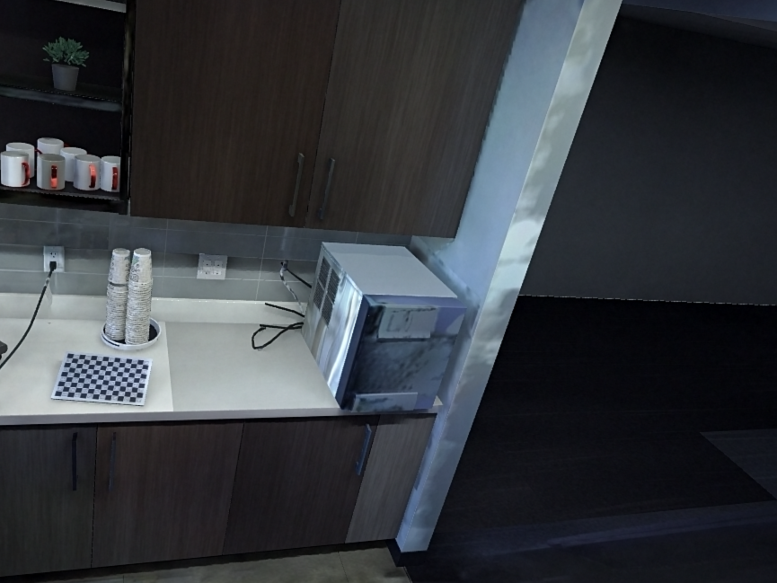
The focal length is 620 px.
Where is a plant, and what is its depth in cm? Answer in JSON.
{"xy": [71, 43], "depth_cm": 187.4}
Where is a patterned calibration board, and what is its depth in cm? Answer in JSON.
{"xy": [75, 375], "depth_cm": 213.4}
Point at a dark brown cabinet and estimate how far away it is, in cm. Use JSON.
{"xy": [417, 163], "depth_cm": 222.1}
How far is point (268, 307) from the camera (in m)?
2.72
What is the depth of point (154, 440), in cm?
217.7
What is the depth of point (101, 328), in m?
2.49
